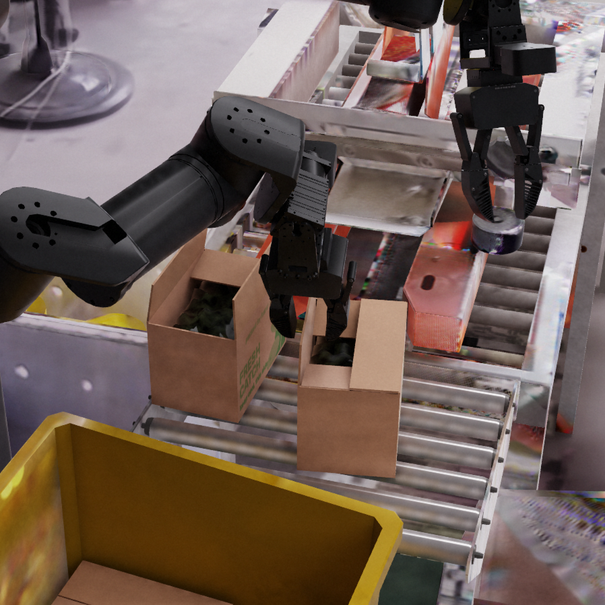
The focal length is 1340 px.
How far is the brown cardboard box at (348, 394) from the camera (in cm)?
163.4
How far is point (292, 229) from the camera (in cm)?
131.3
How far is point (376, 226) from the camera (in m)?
1.729
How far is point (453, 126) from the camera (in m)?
1.503
